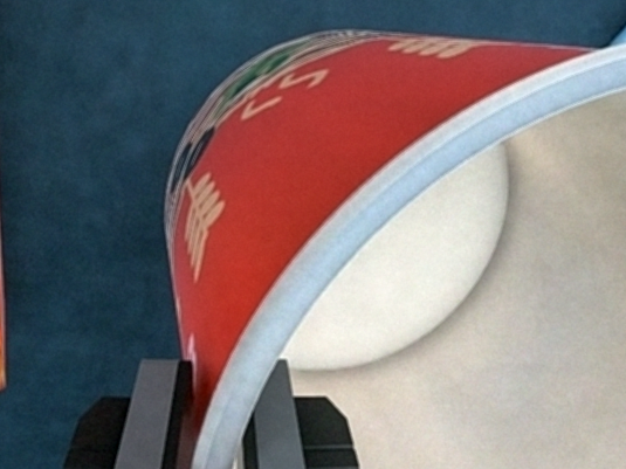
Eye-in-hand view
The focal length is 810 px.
Operator: camera distance: point (583,216) less than point (59,339)? True or false?
Robot: true
Operator: Let me know whether point (476,36) is farther from the camera than 400 mm. True or false?
Robot: false
Operator: Is point (139,180) more distant from the camera than 200 mm? True or false?
Robot: true
Operator: i need the depth for point (225,359)
Report lengths in mm. Use a full sentence.
Robot: The camera depth at point (225,359) is 98 mm.
Operator: How far would I have to move to get from point (476,36) to point (583,216) in a straight line? Report lengths in mm. Use a full sentence.
Robot: The 3D distance between point (476,36) and point (583,216) comes to 113 mm.
Operator: Quick one: depth of point (115,429)? Report lengths in mm. Use a full sentence.
Robot: From the lens, point (115,429) is about 98 mm away.
